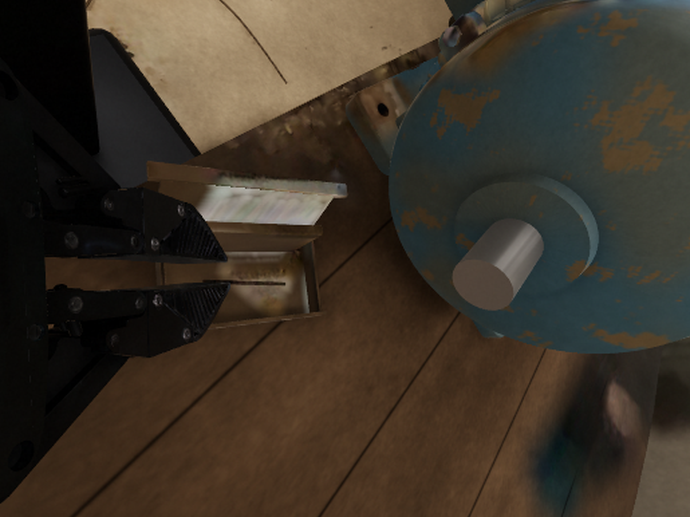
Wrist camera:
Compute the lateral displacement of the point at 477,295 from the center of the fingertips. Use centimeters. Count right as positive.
16.0

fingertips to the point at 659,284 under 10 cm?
No

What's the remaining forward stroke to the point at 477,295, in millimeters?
37

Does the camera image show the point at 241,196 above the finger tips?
Yes

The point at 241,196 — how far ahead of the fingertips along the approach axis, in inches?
2.2

